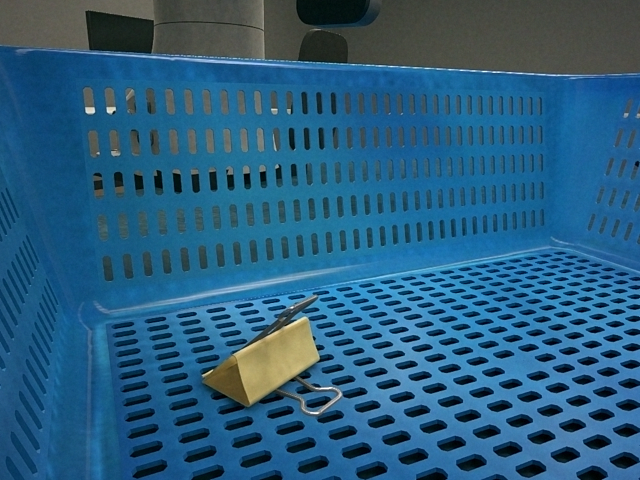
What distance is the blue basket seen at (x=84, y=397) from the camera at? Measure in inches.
5.5 inches.
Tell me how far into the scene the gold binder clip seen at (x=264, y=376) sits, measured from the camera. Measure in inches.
5.6 inches.
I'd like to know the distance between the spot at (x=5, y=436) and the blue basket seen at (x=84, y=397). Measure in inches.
2.0 inches.
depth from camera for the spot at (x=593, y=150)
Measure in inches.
11.4 inches.
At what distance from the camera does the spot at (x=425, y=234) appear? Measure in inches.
10.2 inches.
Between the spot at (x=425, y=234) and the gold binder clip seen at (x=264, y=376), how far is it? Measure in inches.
5.7 inches.
